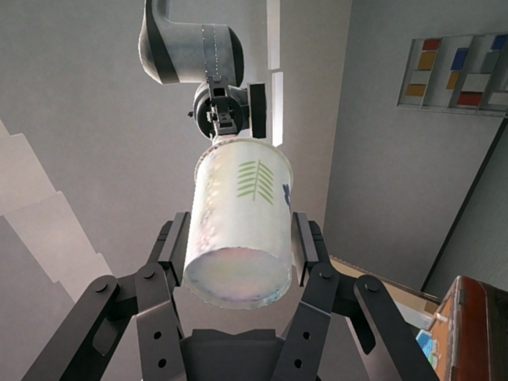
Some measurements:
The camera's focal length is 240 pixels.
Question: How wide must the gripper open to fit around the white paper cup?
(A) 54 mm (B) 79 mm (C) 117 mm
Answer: (A)

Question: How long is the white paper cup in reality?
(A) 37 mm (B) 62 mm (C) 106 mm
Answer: (C)

